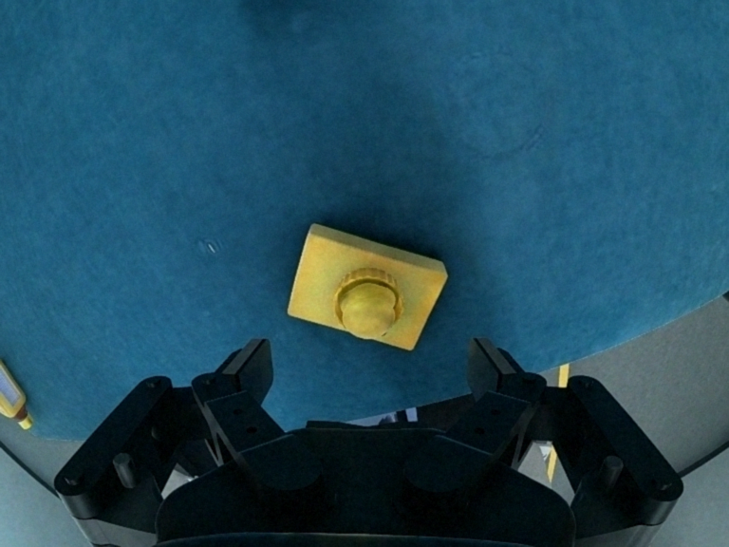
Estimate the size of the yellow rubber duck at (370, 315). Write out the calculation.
Actual span ≈ 3.5 cm
Opposite edges: (364, 283), (374, 337)
Apparent span = √((374 − 364)² + (337 − 283)²) = 55 px
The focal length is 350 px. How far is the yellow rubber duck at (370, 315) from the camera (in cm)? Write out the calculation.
Distance = focal length × actual span / apparent span = 350 × 3.5 / 55 = 22.3 cm
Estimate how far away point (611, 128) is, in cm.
19.6
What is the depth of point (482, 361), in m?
0.123
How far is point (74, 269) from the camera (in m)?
0.264
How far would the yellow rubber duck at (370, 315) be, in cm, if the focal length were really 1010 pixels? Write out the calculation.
Distance = focal length × actual span / apparent span = 1010 × 3.5 / 55 = 64.3 cm
